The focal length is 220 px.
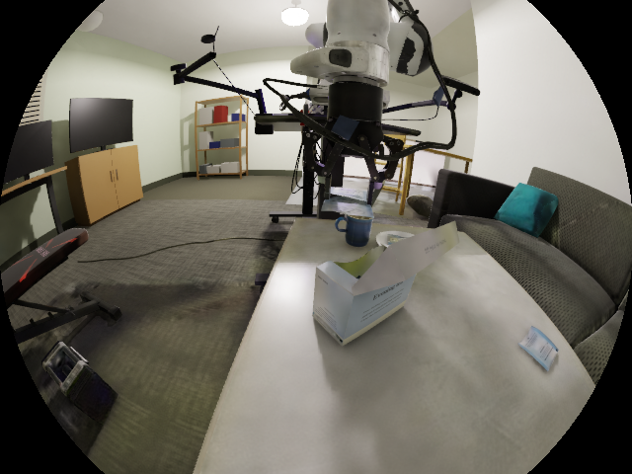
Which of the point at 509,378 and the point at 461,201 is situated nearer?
the point at 509,378

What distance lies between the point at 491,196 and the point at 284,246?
3.387 ft

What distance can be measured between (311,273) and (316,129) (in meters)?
0.25

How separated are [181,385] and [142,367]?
0.597ft

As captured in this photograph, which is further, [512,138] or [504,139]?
[504,139]

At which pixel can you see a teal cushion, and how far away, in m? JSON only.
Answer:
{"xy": [522, 216], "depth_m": 0.645}

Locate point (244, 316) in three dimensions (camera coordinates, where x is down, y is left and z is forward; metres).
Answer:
(0.329, 0.296, 0.831)

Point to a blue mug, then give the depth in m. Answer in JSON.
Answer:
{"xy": [355, 237], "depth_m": 0.469}

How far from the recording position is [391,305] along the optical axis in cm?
27.6

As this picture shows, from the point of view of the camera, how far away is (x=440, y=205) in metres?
0.90

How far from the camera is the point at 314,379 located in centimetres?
19.8

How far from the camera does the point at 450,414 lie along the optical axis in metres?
0.14

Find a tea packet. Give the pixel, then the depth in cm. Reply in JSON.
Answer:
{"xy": [537, 343], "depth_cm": 18.7}

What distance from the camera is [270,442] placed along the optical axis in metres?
0.13

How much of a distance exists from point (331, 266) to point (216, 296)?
86.0cm

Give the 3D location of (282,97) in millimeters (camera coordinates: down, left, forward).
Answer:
(-151, 36, 202)

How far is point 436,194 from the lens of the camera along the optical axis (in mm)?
936

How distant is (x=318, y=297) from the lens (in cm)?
26.4

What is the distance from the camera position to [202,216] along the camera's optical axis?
185.4 centimetres

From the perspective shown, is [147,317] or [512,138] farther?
[512,138]
